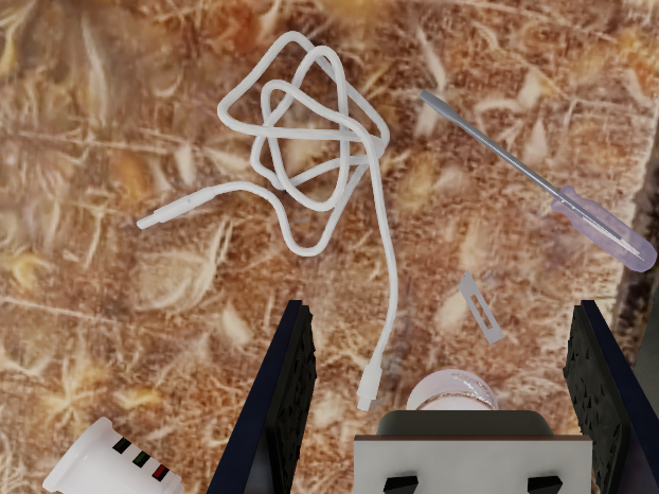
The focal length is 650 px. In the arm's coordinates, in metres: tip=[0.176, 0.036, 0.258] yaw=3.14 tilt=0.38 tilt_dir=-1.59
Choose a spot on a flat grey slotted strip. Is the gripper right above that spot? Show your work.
Flat grey slotted strip: at (470, 289)
Where the gripper would land: (429, 274)
Gap right in the picture ≈ 0.022 m
Gap up in the picture ≈ -0.008 m
Picture right, in the arm's axes = (cos(yaw), sin(yaw)) = (cos(3.14), sin(3.14)) = (-1.000, 0.002)
Picture up, in the arm's axes = (-sin(yaw), cos(yaw)) = (-0.002, -1.000)
Move = gap right × picture right + gap up × picture up = 0.022 × (-1.000, 0.002) + (-0.008) × (-0.002, -1.000) = (-0.022, 0.008) m
Goal = tip + move = (0.176, 0.036) + (-0.022, 0.008) = (0.154, 0.044) m
Distance to move = √((-0.022)² + 0.008²) = 0.023 m
Lined up (within 0.02 m)? 0.023 ≥ 0.02, so no
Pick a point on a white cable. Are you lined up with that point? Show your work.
White cable: at (268, 128)
Where the gripper would land: (429, 274)
Gap right in the picture ≈ -0.074 m
Gap up in the picture ≈ 0.073 m
Picture right, in the arm's axes = (cos(yaw), sin(yaw)) = (cos(3.14), sin(3.14)) = (-1.000, 0.002)
Picture up, in the arm's axes = (-sin(yaw), cos(yaw)) = (-0.002, -1.000)
Move = gap right × picture right + gap up × picture up = -0.074 × (-1.000, 0.002) + 0.073 × (-0.002, -1.000) = (0.074, -0.073) m
Goal = tip + move = (0.176, 0.036) + (0.074, -0.073) = (0.250, -0.037) m
Distance to move = √(0.074² + (-0.073)²) = 0.104 m
Lined up (within 0.02 m)? 0.104 ≥ 0.02, so no
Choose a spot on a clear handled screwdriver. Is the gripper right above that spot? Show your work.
Clear handled screwdriver: at (594, 217)
Where the gripper would land: (429, 274)
Gap right in the picture ≈ 0.084 m
Gap up in the picture ≈ 0.031 m
Picture right, in the arm's axes = (cos(yaw), sin(yaw)) = (cos(3.14), sin(3.14)) = (-1.000, 0.002)
Picture up, in the arm's axes = (-sin(yaw), cos(yaw)) = (-0.002, -1.000)
Move = gap right × picture right + gap up × picture up = 0.084 × (-1.000, 0.002) + 0.031 × (-0.002, -1.000) = (-0.084, -0.031) m
Goal = tip + move = (0.176, 0.036) + (-0.084, -0.031) = (0.092, 0.005) m
Distance to move = √((-0.084)² + (-0.031)²) = 0.090 m
Lined up (within 0.02 m)? 0.090 ≥ 0.02, so no
